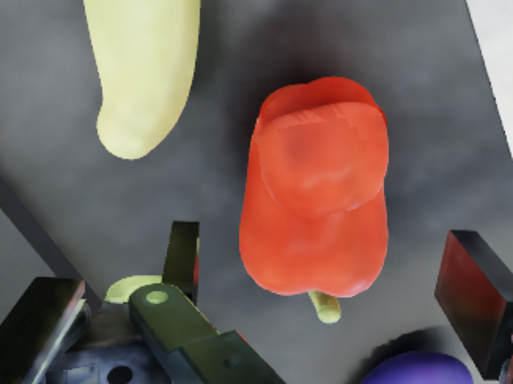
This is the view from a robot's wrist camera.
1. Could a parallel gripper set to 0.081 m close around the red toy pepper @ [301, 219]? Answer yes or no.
yes
